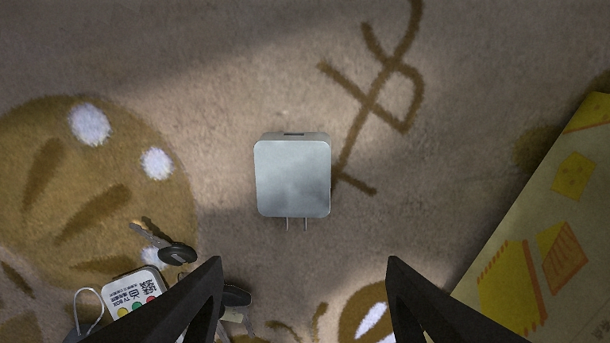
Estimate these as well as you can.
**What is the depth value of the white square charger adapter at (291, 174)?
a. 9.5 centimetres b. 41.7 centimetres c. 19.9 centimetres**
c. 19.9 centimetres

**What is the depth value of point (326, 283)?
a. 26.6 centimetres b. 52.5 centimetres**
a. 26.6 centimetres

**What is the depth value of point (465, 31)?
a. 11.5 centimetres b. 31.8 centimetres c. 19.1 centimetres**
c. 19.1 centimetres

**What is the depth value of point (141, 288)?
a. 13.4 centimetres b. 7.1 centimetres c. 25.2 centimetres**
c. 25.2 centimetres

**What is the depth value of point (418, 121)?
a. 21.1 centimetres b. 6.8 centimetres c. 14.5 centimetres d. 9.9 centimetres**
a. 21.1 centimetres

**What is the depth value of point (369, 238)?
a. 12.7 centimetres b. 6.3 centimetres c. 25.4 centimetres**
c. 25.4 centimetres

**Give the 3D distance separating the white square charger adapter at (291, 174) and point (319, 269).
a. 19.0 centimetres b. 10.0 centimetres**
b. 10.0 centimetres

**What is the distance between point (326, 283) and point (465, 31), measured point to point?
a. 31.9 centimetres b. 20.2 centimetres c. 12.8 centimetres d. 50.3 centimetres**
b. 20.2 centimetres

